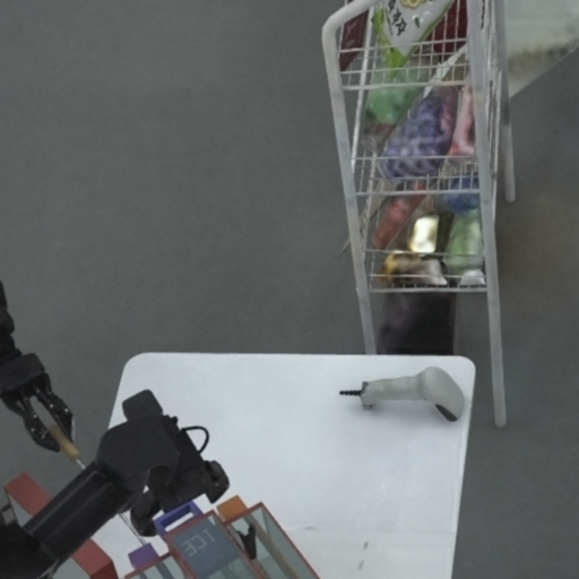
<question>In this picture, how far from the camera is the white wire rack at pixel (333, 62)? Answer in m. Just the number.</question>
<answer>3.82</answer>
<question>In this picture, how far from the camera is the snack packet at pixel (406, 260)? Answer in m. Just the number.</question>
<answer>4.22</answer>
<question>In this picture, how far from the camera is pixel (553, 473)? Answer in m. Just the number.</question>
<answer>4.38</answer>
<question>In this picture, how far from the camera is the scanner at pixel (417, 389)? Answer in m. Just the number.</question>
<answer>3.51</answer>
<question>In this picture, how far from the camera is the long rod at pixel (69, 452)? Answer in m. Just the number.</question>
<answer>3.45</answer>
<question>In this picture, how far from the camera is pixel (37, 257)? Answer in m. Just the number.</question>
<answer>5.03</answer>
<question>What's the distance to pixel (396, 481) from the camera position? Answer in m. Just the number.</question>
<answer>3.47</answer>
